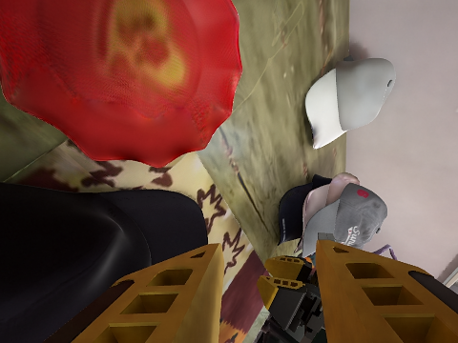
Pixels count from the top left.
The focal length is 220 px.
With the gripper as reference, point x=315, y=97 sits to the right.
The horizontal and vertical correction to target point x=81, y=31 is 5 in left and 4 in up.
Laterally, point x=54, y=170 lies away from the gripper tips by 7 in left.
